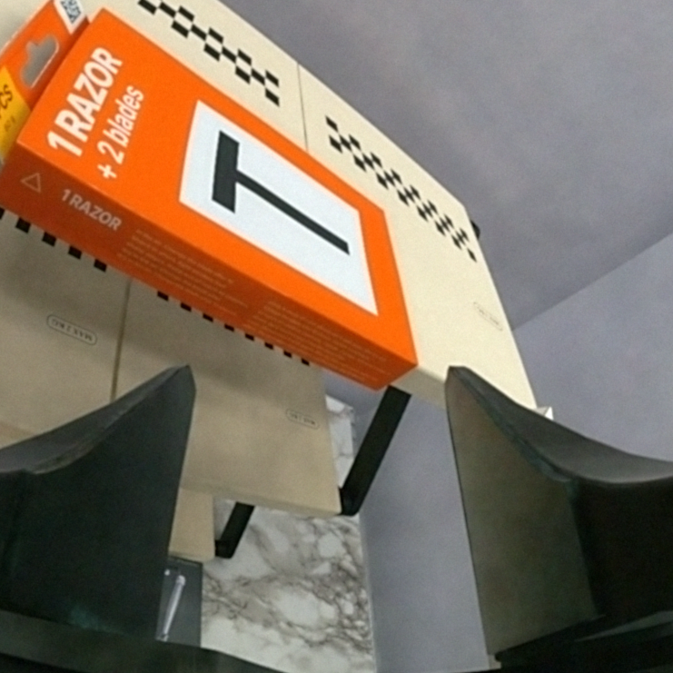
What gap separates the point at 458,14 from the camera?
0.454 meters

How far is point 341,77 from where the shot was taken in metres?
0.508

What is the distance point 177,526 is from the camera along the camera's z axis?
1.919 ft

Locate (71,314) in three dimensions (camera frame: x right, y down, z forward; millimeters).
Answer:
(-197, -14, 377)

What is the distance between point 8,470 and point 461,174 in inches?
24.27

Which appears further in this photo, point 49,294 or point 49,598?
point 49,294

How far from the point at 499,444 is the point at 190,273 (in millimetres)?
114

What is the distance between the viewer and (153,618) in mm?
113

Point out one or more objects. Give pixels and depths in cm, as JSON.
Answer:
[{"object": "orange shaving razor box", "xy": [78, 174], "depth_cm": 13.7}]

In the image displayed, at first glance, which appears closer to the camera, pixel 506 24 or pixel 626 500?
pixel 626 500

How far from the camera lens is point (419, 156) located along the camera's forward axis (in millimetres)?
591

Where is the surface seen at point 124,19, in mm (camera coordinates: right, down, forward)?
(-110, -160, 234)

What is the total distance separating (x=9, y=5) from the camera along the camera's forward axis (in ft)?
0.566

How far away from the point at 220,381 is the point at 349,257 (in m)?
0.259

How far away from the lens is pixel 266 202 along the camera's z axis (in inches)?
8.23

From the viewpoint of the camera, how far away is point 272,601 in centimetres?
65.7

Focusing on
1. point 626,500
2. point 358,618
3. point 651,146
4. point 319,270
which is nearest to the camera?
point 626,500

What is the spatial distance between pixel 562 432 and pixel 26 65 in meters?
0.212
